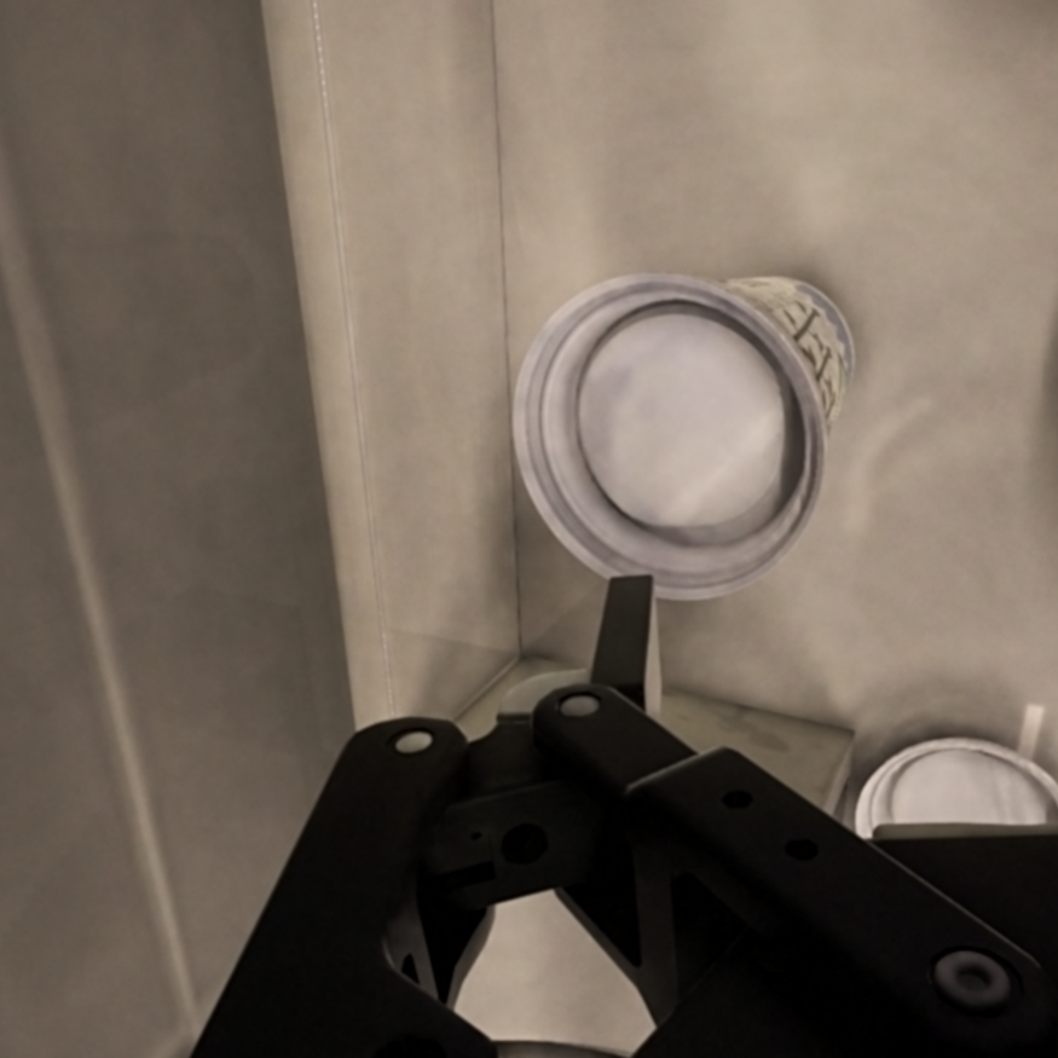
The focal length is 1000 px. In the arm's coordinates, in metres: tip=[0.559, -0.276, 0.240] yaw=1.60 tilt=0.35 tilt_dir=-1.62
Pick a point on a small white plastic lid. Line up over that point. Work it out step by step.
Small white plastic lid: at (612, 409)
Spot straight below the gripper: (994, 351)
Error right in the picture ~ -0.099 m
Error up in the picture ~ 0.002 m
Picture right, in the arm's axes = (cos(yaw), sin(yaw)) = (cos(1.60), sin(1.60)) = (-0.029, 1.000)
Picture up, in the arm's axes = (-sin(yaw), cos(yaw)) = (-1.000, -0.029)
Move = error right * picture right + error up * picture up = -0.099 * (-0.029, 1.000) + 0.002 * (-1.000, -0.029) = (0.001, -0.099) m
New position = tip + move = (0.559, -0.276) + (0.001, -0.099) = (0.560, -0.375) m
Distance to move = sqrt(0.001**2 + (-0.099)**2) = 0.099 m
Lined up before the move (within 0.02 m)? 0.099 >= 0.02, so no
